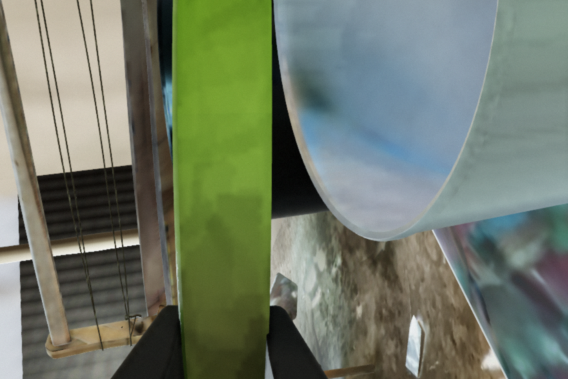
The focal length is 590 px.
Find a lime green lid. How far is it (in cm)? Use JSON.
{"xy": [211, 101], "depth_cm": 7.5}
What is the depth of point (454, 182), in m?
0.121
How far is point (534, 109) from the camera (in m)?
0.112
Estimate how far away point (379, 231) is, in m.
0.162
